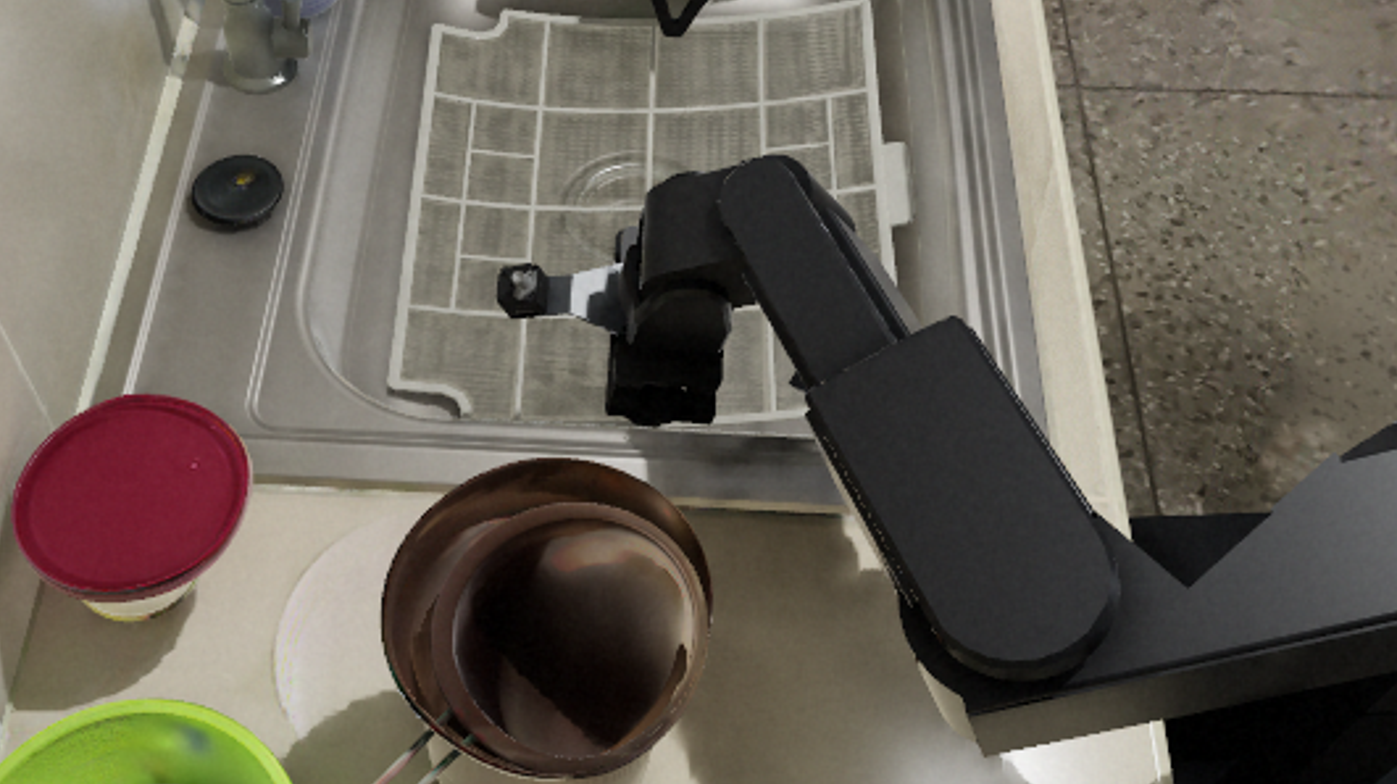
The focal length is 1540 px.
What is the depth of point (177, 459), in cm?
80.6
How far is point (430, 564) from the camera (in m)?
0.711
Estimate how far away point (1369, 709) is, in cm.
118.8
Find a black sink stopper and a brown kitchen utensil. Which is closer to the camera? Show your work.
Black sink stopper: pixel (217, 185), depth ≈ 99.0 cm
Brown kitchen utensil: pixel (564, 672), depth ≈ 77.1 cm
Compare the depths: 77.1 < 99.0
Closer: brown kitchen utensil
